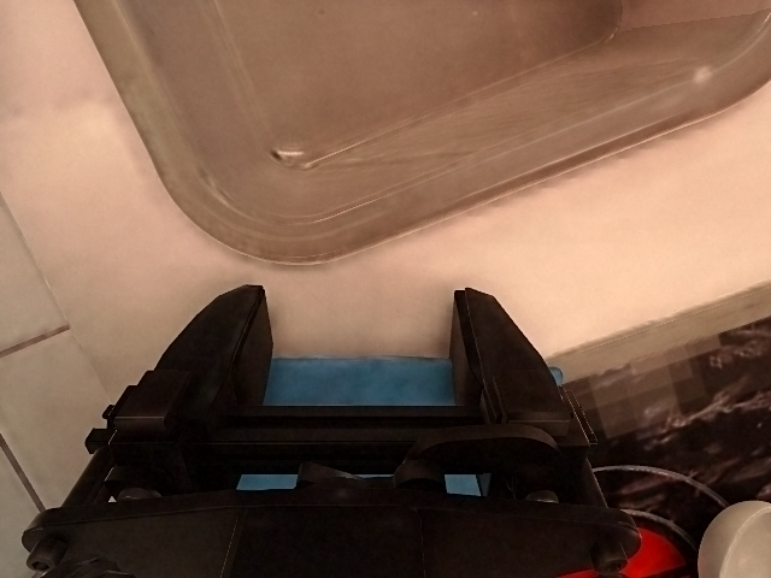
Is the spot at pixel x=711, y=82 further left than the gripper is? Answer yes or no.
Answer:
No.
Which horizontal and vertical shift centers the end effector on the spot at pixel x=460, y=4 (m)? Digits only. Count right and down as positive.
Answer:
0.037, -0.076
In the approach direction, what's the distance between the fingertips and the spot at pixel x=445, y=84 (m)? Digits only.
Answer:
0.091
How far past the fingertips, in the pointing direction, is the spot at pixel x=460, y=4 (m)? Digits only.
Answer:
0.101
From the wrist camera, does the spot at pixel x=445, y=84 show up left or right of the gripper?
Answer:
right
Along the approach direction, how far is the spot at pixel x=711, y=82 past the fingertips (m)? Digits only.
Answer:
0.019
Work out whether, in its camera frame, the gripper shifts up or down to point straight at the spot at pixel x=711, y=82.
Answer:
up
